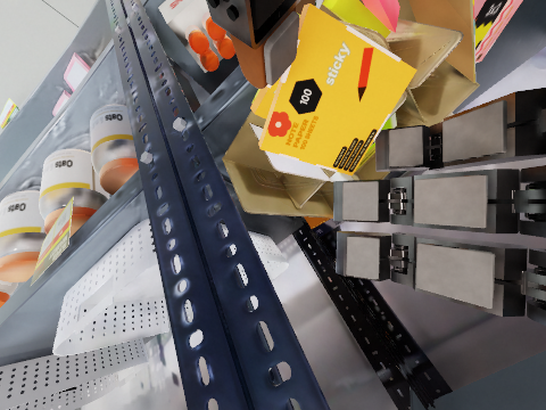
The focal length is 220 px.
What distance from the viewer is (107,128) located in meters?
0.472

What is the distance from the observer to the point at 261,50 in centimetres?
9.2

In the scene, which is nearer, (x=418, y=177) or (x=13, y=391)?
(x=418, y=177)

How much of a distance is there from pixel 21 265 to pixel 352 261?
27.76 inches

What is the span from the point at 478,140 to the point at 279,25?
119 mm

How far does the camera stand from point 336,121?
14.2 centimetres

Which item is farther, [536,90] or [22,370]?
[22,370]

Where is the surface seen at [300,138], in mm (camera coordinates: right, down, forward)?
(21, -45, 146)

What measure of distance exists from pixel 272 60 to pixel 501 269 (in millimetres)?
140

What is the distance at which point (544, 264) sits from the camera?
3.34 inches

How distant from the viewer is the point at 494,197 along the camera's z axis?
97 mm

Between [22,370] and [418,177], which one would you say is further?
[22,370]

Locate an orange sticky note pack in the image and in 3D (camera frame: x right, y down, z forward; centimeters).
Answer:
(334,126), at (4.4, -5.3, 14.4)

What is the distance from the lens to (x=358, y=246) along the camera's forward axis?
0.137 meters

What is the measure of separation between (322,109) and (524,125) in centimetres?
10.0

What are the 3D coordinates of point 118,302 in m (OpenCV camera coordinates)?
(-0.280, 0.180, 0.429)

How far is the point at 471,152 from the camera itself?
11.5 cm

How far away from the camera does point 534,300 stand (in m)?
0.089
